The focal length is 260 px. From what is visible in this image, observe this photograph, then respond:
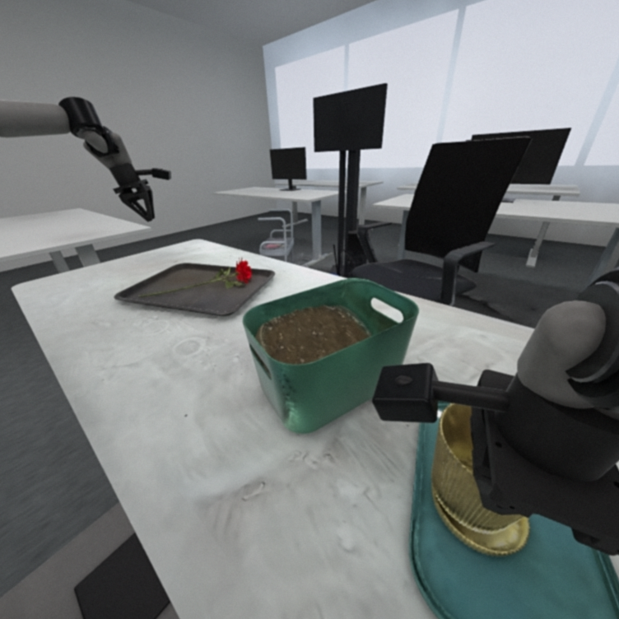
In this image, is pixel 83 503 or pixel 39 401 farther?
pixel 39 401

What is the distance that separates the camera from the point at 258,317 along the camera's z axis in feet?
1.42

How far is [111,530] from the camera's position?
28.07 inches

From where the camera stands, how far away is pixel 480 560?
26.1 centimetres

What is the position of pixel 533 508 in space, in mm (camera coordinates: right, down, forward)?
(119, 106, 142)

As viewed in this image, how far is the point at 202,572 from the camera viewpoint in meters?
0.26

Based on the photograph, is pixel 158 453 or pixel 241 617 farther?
pixel 158 453

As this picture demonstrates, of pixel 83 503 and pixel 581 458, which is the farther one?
pixel 83 503

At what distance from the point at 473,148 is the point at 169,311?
1.41 m

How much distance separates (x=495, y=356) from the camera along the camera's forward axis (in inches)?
20.44

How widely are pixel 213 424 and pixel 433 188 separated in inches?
56.94

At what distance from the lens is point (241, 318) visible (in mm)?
669

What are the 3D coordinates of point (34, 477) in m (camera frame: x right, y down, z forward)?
(-1.085, 0.663, 1.034)

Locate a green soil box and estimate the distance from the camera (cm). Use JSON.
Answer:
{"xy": [338, 383], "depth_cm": 35.4}

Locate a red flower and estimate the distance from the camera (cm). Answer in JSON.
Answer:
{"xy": [244, 273], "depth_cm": 84.9}

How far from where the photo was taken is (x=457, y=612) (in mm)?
232

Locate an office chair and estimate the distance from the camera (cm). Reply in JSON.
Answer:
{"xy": [462, 220], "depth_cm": 123.7}

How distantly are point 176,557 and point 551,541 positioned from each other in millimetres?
382

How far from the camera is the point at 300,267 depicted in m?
0.96

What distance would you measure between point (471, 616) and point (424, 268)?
1.43 meters
